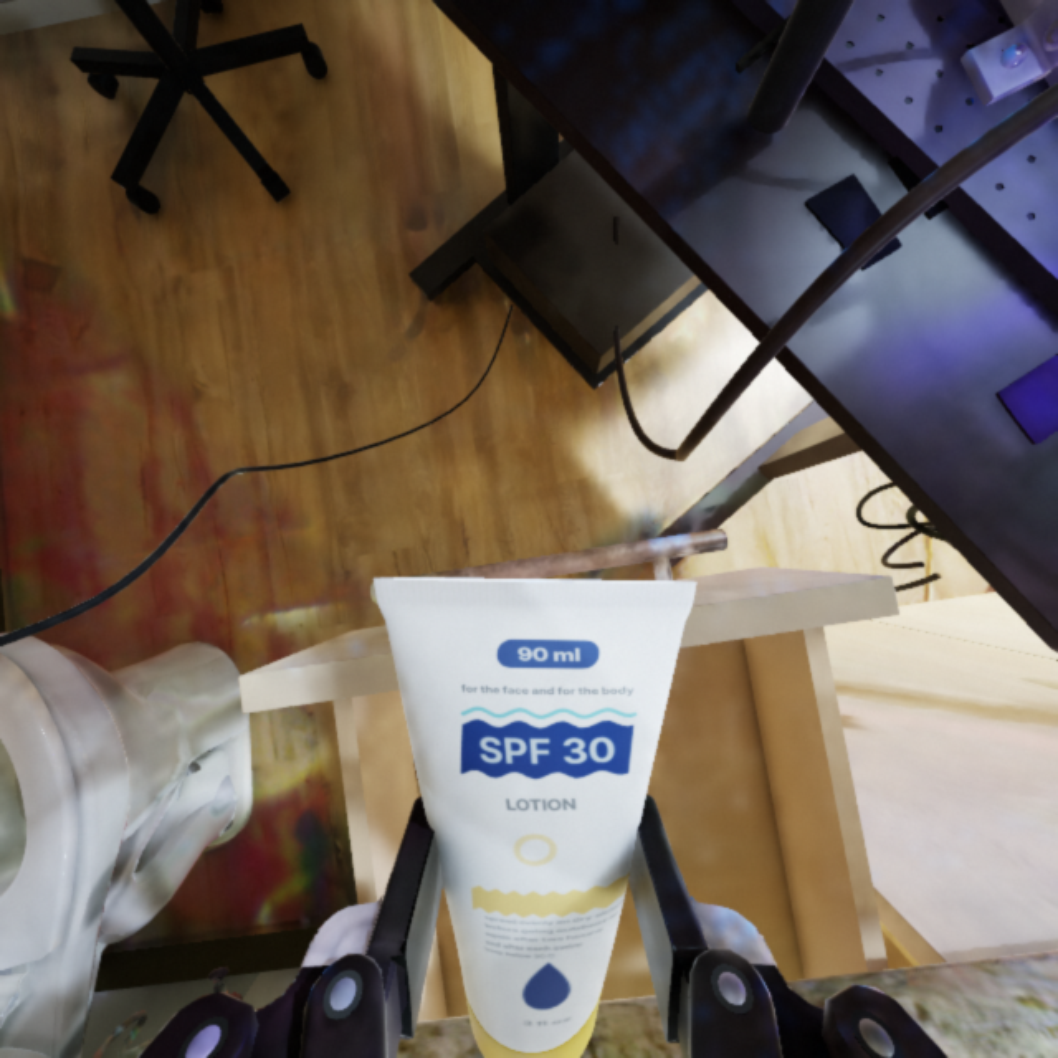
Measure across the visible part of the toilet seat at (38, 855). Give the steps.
Real size ≈ 34.3 cm
Edges: (38, 693), (38, 960)
Size in the image = 960 - 693 = 267 px
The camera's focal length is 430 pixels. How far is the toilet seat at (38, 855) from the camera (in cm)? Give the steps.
Depth = focal length × real size / size in the image = 430 × 34.3 / 267 = 55.2 cm
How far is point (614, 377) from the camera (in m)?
0.999
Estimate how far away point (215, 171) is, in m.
1.070
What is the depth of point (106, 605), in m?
1.023
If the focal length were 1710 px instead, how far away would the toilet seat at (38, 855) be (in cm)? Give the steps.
Depth = focal length × real size / size in the image = 1710 × 34.3 / 267 = 219.7 cm
